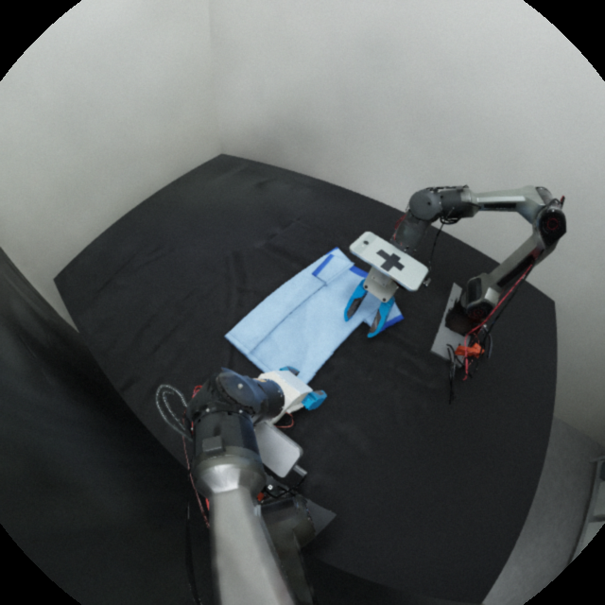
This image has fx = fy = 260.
Say which is more distant from the camera: the spot at pixel 544,256 or the spot at pixel 579,222. -> The spot at pixel 579,222
Which one is more in the foreground, the spot at pixel 209,263 or the spot at pixel 324,433? -> The spot at pixel 324,433
Range to the spot at pixel 170,103? Don't use digits. -> Seven hundred eighty-one millimetres
Does the spot at pixel 302,230 sit beyond the 2000 millimetres mark from the camera? (Y/N) -> N
In the actual world, the spot at pixel 544,256 is how far from the spot at pixel 302,230? Don't use digits. -> Seven hundred two millimetres
What's the range from the camera to the spot at pixel 410,160? Don't use digits. -> Seven hundred seventy-three millimetres
Find the distance between the spot at pixel 209,263 and the spot at pixel 324,433. Don't use digits. -> Five hundred seventy millimetres
